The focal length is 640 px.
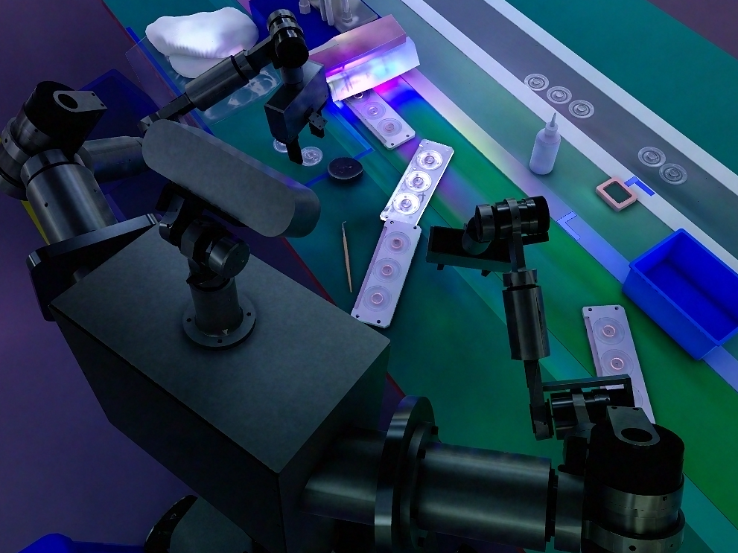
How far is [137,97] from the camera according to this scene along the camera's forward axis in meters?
2.131

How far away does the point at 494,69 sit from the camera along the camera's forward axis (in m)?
1.486

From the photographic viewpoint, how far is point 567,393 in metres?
0.874

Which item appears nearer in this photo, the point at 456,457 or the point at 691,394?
the point at 456,457

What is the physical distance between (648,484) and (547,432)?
35.6 centimetres

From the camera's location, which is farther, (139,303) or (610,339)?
(610,339)

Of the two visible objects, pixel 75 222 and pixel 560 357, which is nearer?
pixel 75 222

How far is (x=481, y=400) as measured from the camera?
1.084 metres

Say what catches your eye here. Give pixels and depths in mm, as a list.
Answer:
- blue bin (675, 272): 1187 mm
- rectangular plate (390, 256): 1227 mm

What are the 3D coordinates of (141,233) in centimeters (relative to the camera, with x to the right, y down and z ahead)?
(-26.2, -5.0, 73.4)

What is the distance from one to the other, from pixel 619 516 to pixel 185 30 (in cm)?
142.7

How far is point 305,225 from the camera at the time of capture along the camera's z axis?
0.494 meters

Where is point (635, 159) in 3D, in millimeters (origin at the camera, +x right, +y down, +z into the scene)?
(556, -244, 1331)

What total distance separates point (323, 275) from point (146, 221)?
1.729 feet

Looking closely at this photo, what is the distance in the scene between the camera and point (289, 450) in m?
0.535

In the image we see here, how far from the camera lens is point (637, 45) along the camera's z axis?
1507 mm

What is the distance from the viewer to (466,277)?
1206 millimetres

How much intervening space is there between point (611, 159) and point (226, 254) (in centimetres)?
106.0
